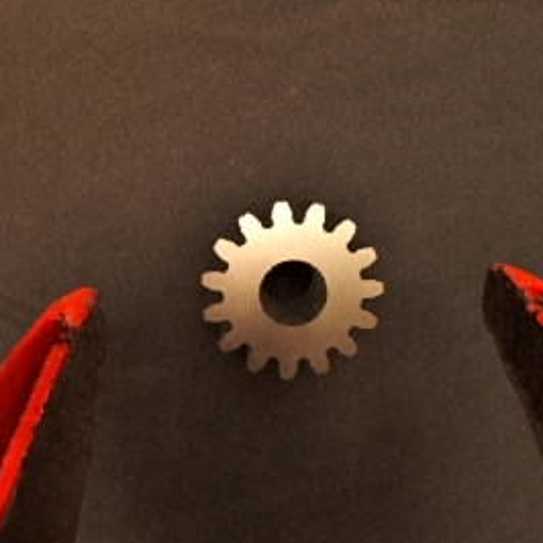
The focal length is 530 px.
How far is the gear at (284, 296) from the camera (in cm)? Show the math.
Physical span ≈ 3.7 cm
Endpoints: (247, 345), (346, 216)
Apparent span = √((346 - 247)² + (345 - 216)²) = 163 px
Distance from the camera = focal length · physical span / apparent span = 530 · 3.7 / 163 = 12.0 cm
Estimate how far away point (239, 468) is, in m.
0.148
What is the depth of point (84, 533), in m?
0.147
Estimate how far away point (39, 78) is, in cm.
13.8
